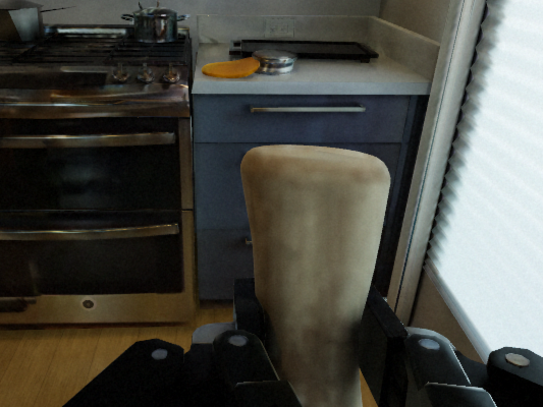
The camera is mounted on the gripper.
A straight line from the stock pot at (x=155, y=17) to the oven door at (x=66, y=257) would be 0.84m long.
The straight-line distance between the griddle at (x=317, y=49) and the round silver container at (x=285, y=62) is 0.33m.
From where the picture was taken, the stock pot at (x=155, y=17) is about 1.54m away.
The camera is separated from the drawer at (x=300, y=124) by 1.44m.
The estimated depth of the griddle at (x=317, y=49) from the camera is 1.71m.
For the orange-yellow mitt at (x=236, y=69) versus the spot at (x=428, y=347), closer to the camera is the spot at (x=428, y=347).
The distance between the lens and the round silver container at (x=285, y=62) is 1.44m.
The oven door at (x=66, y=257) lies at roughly 1.48m from the camera.
